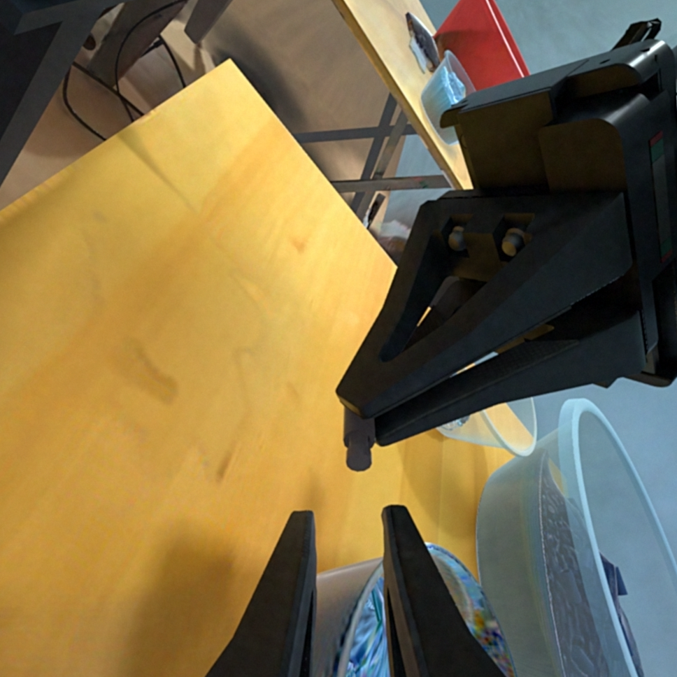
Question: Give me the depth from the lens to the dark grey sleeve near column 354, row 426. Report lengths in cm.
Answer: The dark grey sleeve near column 354, row 426 sits about 11.6cm away.

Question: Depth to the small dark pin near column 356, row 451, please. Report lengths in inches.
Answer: About 4.3in.

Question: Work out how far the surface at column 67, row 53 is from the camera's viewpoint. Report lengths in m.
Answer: It's roughly 0.306m from the lens.

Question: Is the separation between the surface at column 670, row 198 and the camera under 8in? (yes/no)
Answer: Yes.

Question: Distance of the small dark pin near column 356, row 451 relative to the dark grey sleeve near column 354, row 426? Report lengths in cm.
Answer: 0.8cm

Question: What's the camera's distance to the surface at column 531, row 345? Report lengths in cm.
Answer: 12.4cm.

